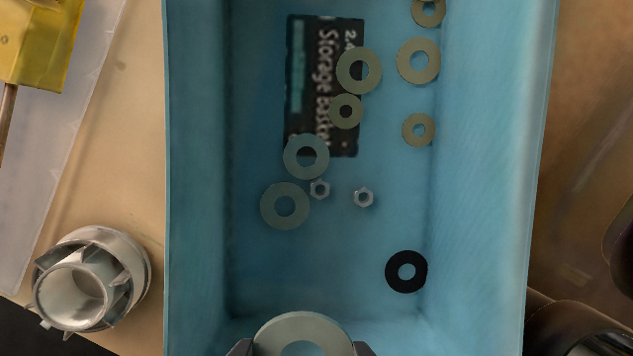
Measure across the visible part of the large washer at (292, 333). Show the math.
True size ≈ 2.1 cm
Opposite edges: (257, 333), (347, 333)
Apparent size = 347 - 257 = 90 px
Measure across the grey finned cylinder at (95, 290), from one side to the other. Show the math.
True size ≈ 4.7 cm
Opposite edges: (53, 246), (122, 318)
Apparent size = √((122 - 53)² + (318 - 246)²) = 100 px
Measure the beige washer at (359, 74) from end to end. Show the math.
True size ≈ 2.3 cm
Opposite edges: (359, 46), (359, 93)
Apparent size = 93 - 46 = 47 px
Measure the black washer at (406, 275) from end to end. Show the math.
True size ≈ 2.5 cm
Opposite edges: (406, 250), (406, 293)
Apparent size = 293 - 250 = 43 px
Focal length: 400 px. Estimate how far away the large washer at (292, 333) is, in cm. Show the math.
Depth = focal length × true size / apparent size = 400 × 2.1 / 90 = 9.3 cm
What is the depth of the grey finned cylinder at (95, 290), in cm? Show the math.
Depth = focal length × true size / apparent size = 400 × 4.7 / 100 = 18.8 cm
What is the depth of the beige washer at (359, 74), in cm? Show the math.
Depth = focal length × true size / apparent size = 400 × 2.3 / 47 = 19.6 cm
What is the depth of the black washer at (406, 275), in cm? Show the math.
Depth = focal length × true size / apparent size = 400 × 2.5 / 43 = 23.3 cm
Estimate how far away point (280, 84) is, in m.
0.20
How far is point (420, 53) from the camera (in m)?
0.20
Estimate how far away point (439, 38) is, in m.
0.20
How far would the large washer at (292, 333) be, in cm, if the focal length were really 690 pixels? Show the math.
Depth = focal length × true size / apparent size = 690 × 2.1 / 90 = 16.1 cm
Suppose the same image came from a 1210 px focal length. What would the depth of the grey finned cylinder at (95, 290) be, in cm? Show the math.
Depth = focal length × true size / apparent size = 1210 × 4.7 / 100 = 56.9 cm
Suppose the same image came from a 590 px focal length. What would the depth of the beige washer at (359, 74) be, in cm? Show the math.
Depth = focal length × true size / apparent size = 590 × 2.3 / 47 = 28.9 cm
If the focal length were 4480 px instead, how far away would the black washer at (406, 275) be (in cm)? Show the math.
Depth = focal length × true size / apparent size = 4480 × 2.5 / 43 = 260.5 cm
